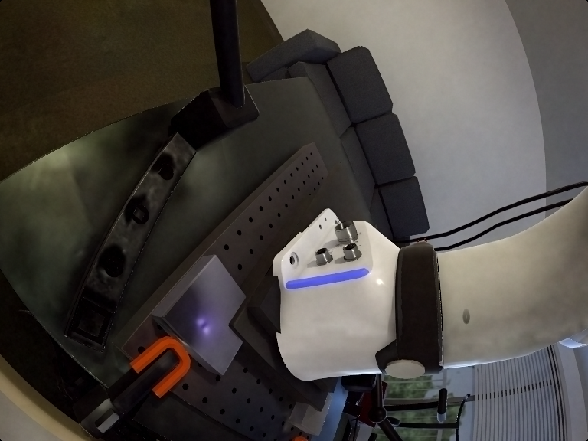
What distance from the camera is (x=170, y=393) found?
0.507ft

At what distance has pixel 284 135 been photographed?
433 millimetres

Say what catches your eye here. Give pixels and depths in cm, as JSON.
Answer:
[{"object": "long narrow bar", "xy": [118, 247], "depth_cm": 15.3}]

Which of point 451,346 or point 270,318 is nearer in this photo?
point 451,346

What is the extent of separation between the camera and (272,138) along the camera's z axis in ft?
1.308

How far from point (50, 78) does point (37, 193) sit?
100.7cm

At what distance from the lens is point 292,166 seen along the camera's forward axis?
0.379m

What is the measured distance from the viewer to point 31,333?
40.5cm

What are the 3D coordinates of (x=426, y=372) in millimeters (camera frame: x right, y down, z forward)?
(110, 127, 164)

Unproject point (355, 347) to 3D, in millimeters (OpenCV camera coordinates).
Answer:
(51, 104, 186)

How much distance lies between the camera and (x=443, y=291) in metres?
0.162

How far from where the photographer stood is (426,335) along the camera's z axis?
154mm

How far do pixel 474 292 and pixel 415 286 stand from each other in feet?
0.155

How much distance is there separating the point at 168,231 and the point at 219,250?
0.052m

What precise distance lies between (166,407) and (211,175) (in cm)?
23.9

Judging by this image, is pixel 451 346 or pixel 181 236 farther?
pixel 181 236

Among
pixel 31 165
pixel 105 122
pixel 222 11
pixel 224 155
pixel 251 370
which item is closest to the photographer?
pixel 31 165

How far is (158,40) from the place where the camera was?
3.302 feet
